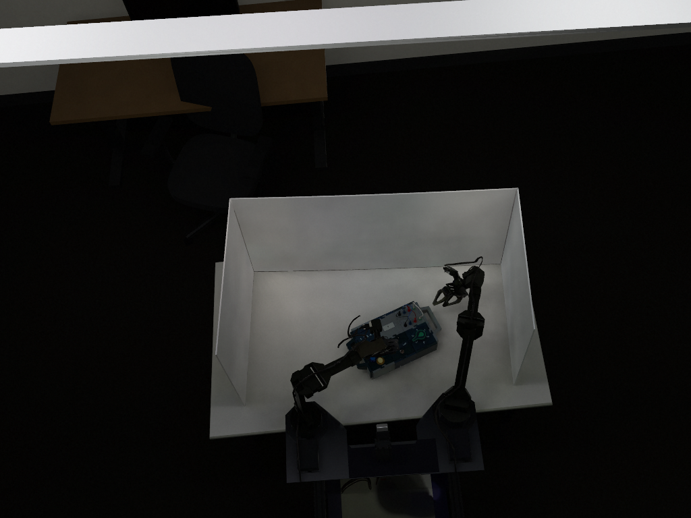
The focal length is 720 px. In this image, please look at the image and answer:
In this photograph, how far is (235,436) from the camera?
9.742 feet

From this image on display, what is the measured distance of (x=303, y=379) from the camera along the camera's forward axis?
2.467 meters

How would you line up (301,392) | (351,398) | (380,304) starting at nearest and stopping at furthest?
1. (301,392)
2. (351,398)
3. (380,304)

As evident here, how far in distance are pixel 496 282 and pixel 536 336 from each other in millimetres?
296

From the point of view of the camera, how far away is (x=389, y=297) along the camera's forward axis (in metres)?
3.218

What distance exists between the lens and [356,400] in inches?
118.29

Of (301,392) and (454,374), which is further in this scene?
(454,374)

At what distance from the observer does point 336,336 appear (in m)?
3.146

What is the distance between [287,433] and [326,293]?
2.245 ft

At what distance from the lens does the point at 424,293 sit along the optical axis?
3.217 m

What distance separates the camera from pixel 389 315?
3.090m

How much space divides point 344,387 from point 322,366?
53.6 centimetres

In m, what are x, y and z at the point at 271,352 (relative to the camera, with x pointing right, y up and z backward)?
(-0.322, -0.408, -3.132)

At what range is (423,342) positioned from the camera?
3021 millimetres

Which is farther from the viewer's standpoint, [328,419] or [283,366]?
[283,366]

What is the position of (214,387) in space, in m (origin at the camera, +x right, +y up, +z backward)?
(-0.562, -0.550, -3.074)

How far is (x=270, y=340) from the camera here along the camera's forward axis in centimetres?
315.8

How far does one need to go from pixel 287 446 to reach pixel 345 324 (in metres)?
0.611

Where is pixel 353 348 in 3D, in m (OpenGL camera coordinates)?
(0.028, -0.320, -2.573)

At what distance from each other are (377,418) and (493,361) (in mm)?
549

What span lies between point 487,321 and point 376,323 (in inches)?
24.57

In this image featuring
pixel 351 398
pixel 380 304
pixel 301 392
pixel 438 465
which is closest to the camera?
pixel 301 392
